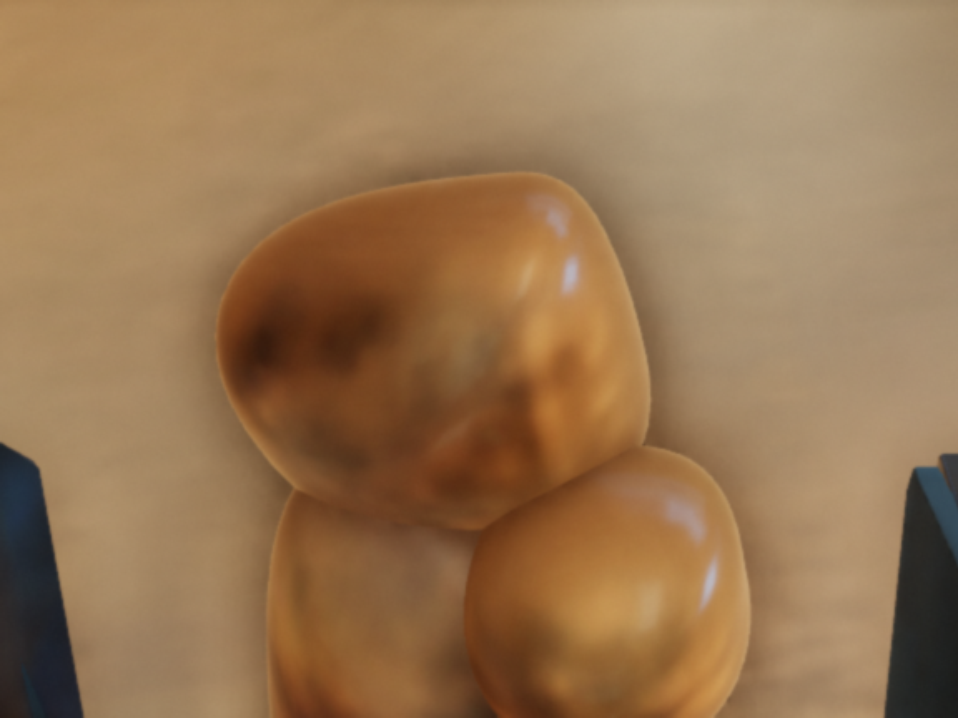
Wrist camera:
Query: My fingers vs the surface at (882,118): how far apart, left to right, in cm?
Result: right 3.2cm
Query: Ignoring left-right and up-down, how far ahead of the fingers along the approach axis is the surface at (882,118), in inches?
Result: 1.9in
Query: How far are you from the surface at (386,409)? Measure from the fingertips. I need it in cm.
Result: 1.6cm
